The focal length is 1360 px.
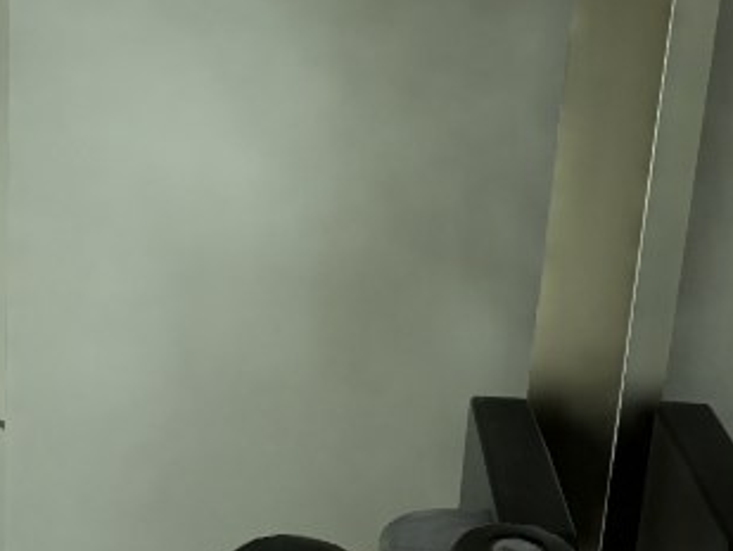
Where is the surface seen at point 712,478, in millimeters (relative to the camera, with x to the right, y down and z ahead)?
(36, 21, 144)

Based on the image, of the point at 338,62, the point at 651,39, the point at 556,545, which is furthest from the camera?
the point at 338,62

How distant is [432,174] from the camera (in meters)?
0.202

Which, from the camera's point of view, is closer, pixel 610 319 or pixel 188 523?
pixel 610 319

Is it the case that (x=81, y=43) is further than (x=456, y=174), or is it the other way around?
(x=81, y=43)

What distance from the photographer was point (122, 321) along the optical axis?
249 millimetres

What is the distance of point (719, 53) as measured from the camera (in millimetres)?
173

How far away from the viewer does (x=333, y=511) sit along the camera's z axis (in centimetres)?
22.6

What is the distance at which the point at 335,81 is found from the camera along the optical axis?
0.210m

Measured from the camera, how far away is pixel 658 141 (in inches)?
5.75

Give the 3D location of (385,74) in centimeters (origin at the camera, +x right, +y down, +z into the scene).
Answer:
(0.3, -3.0, 20.4)

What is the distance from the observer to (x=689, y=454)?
0.149 metres

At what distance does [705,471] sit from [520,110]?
0.065 metres

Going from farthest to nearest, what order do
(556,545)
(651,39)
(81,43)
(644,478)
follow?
(81,43), (644,478), (651,39), (556,545)

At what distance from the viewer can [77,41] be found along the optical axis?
0.797 ft

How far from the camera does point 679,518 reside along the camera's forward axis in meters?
0.149

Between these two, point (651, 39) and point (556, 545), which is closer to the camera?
point (556, 545)

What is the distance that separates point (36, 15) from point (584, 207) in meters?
0.134

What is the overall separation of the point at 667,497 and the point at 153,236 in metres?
0.116

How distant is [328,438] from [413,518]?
0.285 ft

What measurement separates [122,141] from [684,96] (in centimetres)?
12.0

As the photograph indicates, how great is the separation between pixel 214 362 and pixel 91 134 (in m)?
0.048

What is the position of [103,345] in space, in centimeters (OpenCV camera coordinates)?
(-4.9, 1.3, 25.3)
